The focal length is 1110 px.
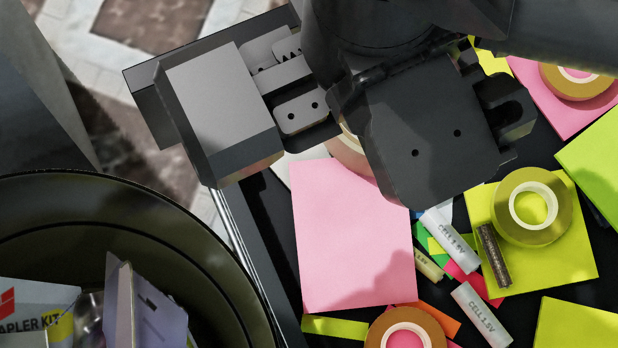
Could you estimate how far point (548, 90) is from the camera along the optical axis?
0.761m

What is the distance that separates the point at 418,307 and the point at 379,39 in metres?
0.344

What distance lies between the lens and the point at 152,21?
0.996 metres

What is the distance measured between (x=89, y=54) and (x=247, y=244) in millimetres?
397

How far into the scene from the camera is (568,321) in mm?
727

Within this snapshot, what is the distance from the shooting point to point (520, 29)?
39.4cm

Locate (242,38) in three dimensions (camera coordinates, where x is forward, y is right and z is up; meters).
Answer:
(0.664, -0.040, 0.081)

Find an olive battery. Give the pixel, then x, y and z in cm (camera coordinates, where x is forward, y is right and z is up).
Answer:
[432,274], at (73.2, 8.2, -6.6)

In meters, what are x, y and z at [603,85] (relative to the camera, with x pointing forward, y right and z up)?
(0.745, 0.198, 0.060)

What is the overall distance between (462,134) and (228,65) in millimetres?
107

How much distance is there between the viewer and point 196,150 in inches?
18.92

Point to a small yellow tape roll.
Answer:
[503, 223]

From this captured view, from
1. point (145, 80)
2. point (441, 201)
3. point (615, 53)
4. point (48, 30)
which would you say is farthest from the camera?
point (48, 30)

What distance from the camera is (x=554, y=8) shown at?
1.270 ft

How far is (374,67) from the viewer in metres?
0.446

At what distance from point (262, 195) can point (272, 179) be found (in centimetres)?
1.3

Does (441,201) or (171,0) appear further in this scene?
(171,0)

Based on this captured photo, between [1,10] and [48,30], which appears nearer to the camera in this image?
[1,10]

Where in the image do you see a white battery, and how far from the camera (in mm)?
(441,236), 732 mm

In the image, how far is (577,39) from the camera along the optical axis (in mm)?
393
